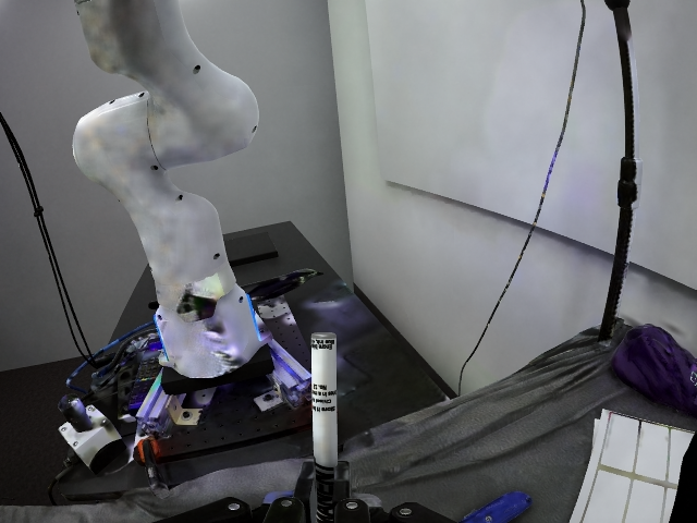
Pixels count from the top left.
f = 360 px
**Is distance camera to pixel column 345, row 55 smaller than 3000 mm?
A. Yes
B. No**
A

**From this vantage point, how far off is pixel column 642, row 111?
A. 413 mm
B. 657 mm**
A

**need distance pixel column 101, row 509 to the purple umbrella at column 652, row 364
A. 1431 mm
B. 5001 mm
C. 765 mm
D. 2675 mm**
C

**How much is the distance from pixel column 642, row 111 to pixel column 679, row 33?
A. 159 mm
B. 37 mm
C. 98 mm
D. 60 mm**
A

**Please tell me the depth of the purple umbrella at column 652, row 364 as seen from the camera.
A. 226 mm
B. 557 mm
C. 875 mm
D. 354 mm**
D

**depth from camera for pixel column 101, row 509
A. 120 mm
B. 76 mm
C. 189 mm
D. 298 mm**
D

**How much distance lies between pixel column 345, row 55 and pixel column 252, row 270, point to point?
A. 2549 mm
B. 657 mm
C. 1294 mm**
C

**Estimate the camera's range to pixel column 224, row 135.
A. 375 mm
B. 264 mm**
A

